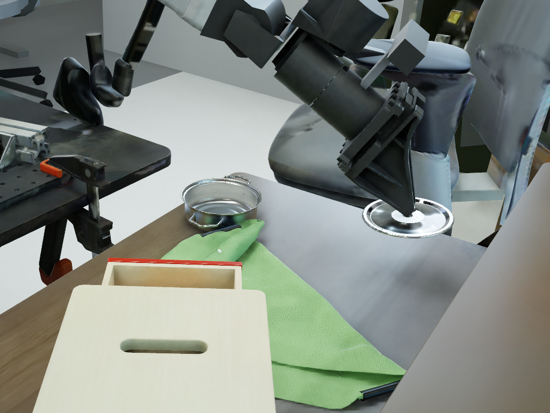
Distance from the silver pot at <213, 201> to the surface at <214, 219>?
About 8.6cm.

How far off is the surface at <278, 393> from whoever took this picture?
About 63.7cm.

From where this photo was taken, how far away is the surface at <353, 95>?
About 73.6cm.

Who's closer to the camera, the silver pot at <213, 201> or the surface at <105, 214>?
The silver pot at <213, 201>.

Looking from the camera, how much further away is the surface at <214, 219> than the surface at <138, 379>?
About 39.0cm.

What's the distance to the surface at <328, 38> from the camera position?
About 71.1cm.

